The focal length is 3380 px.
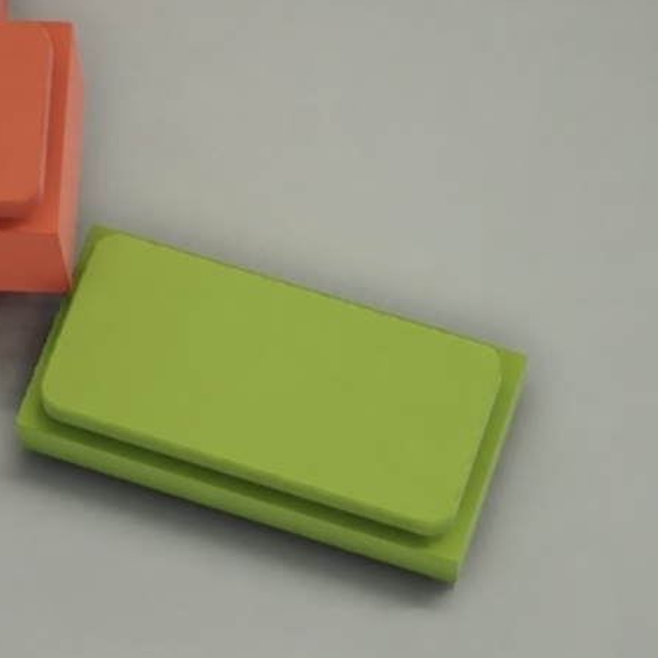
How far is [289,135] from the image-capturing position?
18.88 inches

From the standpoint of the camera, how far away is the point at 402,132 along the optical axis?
0.480 m

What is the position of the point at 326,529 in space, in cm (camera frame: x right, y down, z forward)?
(0.0, 2.7, 45.1)

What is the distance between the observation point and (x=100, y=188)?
18.78 inches

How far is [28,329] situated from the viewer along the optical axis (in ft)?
1.540

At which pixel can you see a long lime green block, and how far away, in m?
(128,394), 0.450 m

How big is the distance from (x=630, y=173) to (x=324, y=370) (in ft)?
0.187

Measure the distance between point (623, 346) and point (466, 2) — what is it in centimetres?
5.7

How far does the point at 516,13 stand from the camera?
486 mm

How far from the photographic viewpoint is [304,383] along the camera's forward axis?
17.73 inches

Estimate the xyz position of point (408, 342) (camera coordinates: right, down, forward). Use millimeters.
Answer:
(11, 2, 452)

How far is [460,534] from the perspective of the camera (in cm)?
44.7

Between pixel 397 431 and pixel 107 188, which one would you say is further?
pixel 107 188

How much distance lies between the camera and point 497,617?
45.3 cm

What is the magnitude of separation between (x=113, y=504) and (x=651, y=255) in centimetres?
8.3

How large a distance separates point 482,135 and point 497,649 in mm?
75

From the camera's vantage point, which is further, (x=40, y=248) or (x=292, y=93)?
(x=292, y=93)
